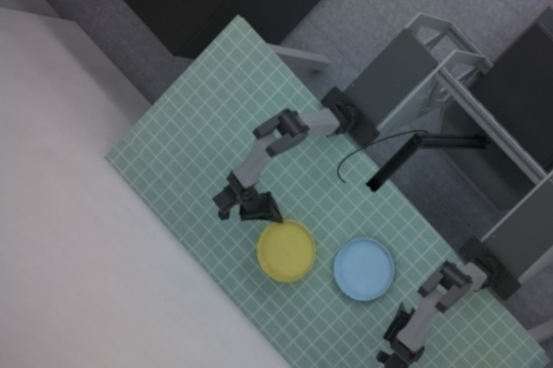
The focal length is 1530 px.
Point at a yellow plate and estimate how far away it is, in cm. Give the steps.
Pixel: (284, 258)
Endpoints: (286, 219), (286, 281)
Span in pixels = 281 - 219 = 62 px
Actual span ≈ 18.2 cm
Depth = focal length × actual span / span in pixels = 1530 × 18.2 / 62 = 449.1 cm
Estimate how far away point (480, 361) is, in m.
4.366
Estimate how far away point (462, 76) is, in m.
4.681
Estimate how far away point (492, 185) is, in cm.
474.5
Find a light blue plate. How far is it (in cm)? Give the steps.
Pixel: (354, 276)
Endpoints: (363, 237), (363, 300)
Span in pixels = 300 - 237 = 63 px
Actual span ≈ 18.3 cm
Depth = focal length × actual span / span in pixels = 1530 × 18.3 / 63 = 444.4 cm
